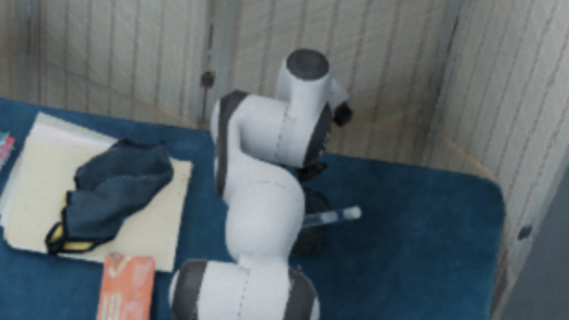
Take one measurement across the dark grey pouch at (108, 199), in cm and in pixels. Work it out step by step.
True size ≈ 12.3 cm
Edges: (77, 170), (127, 218)
Size in pixels = √((127 - 77)² + (218 - 170)²) = 69 px
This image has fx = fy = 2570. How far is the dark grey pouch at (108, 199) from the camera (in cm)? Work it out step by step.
Distance = focal length · true size / size in pixels = 2570 · 12.3 / 69 = 458.1 cm
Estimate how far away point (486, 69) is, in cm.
452.0
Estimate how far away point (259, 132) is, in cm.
401.9
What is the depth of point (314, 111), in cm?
402.0
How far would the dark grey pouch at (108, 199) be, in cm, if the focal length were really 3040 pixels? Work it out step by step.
Distance = focal length · true size / size in pixels = 3040 · 12.3 / 69 = 541.9 cm
